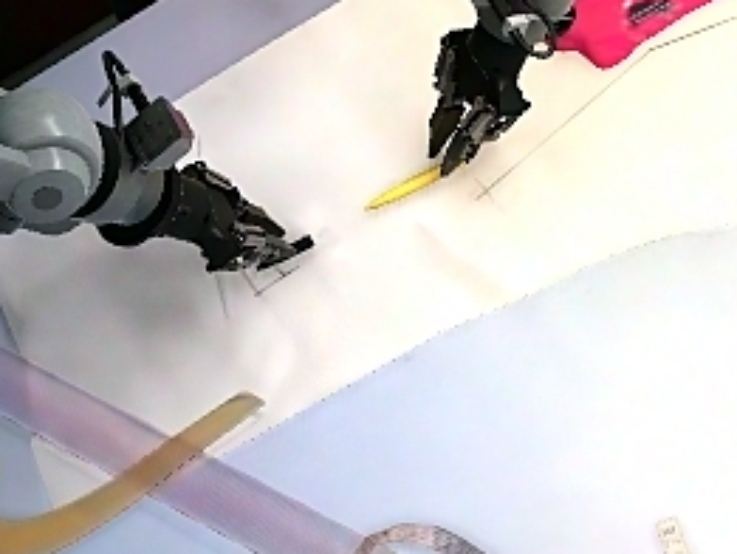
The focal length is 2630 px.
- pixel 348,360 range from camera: 2.13 m
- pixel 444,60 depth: 2.12 m
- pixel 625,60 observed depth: 2.23 m
